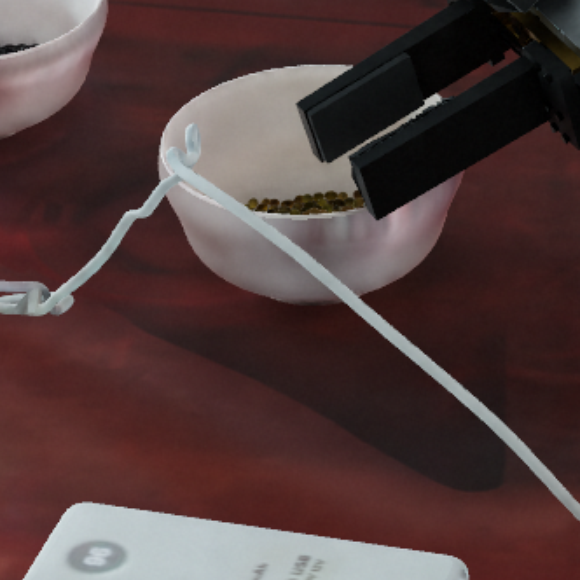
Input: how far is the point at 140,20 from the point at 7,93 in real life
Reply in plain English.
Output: approx 0.5 ft
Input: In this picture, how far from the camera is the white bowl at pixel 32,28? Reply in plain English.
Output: Somewhere near 6.3 ft.
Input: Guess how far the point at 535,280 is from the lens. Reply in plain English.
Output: Roughly 5.8 ft.
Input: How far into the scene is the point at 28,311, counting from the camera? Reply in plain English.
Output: Looks like 5.4 ft.
